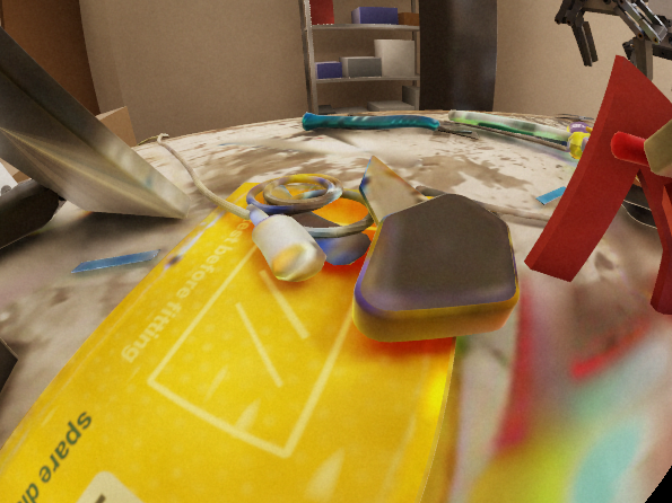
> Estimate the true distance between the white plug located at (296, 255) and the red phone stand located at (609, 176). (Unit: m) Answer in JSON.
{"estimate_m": 0.101}
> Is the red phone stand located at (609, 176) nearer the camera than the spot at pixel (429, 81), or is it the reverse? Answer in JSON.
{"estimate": "red phone stand located at (609, 176)"}
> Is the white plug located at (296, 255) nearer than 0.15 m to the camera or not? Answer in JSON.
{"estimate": true}
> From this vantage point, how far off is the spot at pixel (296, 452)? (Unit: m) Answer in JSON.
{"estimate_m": 0.043}
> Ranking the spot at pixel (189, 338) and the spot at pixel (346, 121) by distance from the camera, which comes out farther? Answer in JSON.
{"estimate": "spot at pixel (346, 121)"}
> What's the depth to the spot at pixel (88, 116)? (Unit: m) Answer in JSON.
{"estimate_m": 0.058}
